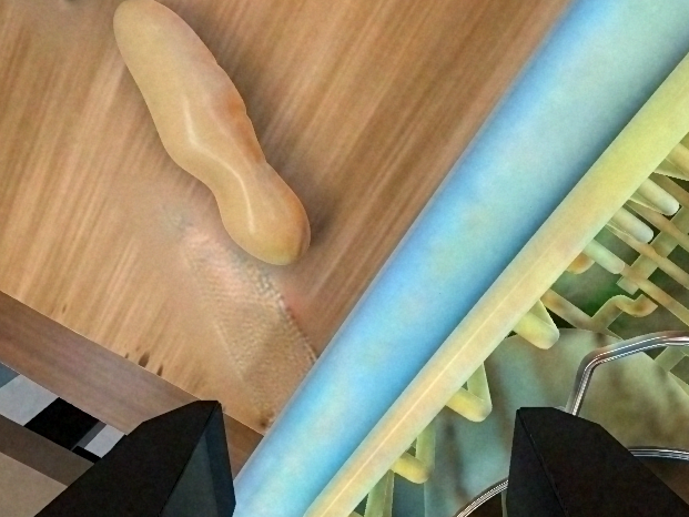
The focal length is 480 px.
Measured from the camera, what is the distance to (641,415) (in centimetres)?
10.6

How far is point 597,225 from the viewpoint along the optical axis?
0.093 meters

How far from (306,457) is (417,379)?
0.138 feet

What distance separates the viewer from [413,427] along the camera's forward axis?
114 mm

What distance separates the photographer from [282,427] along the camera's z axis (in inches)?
5.20

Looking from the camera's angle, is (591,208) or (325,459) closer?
(591,208)

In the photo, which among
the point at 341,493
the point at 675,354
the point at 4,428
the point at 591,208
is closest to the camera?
the point at 591,208

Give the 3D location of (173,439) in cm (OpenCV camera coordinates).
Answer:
(-2.3, 2.4, 6.6)

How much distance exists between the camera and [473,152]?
0.339 feet

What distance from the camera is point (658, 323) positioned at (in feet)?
0.524

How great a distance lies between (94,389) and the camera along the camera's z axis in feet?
0.841

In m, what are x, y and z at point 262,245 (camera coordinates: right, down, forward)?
(-0.028, -0.004, 0.175)

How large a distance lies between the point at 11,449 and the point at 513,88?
33.9 centimetres

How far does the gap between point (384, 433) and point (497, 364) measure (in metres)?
0.046

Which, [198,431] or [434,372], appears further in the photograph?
[434,372]

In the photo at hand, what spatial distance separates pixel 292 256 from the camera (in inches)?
7.12
